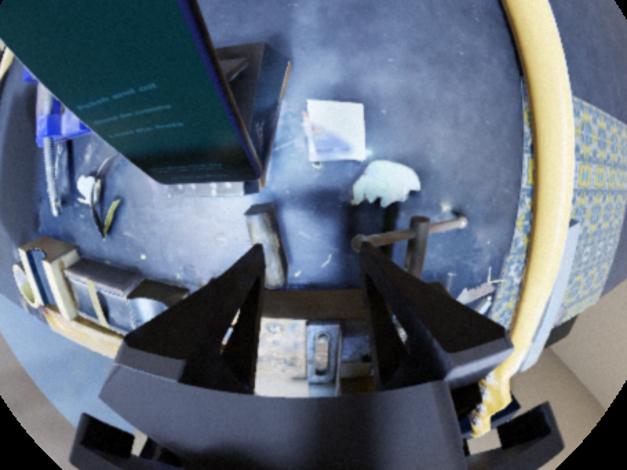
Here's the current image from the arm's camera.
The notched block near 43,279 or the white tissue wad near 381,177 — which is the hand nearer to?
The white tissue wad.
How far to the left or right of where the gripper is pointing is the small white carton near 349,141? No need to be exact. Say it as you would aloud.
Right three centimetres.
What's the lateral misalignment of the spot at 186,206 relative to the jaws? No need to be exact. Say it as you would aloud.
Left eleven centimetres.
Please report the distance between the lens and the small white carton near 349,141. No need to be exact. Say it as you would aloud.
Eighteen centimetres.
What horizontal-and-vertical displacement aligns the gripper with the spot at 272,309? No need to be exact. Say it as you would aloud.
Left three centimetres, then down ten centimetres.
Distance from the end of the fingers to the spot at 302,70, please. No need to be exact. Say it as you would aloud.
Fifteen centimetres.
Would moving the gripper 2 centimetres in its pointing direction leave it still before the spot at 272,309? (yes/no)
Yes.
